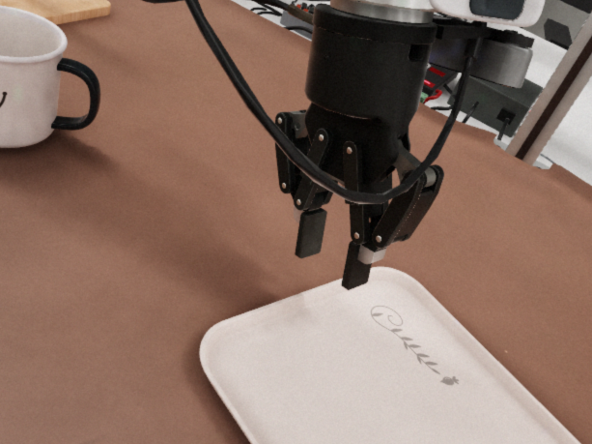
### Is the spot at (65, 261) nearer than 80 cm to the camera or not? Write 1 for yes and 0 for no.
1

### what is distance between the spot at (570, 297) and the white cup @ (22, 99)
54.2 cm

### Which sits further from the lens, the spot at (190, 26) or the white cup @ (22, 99)?
The spot at (190, 26)

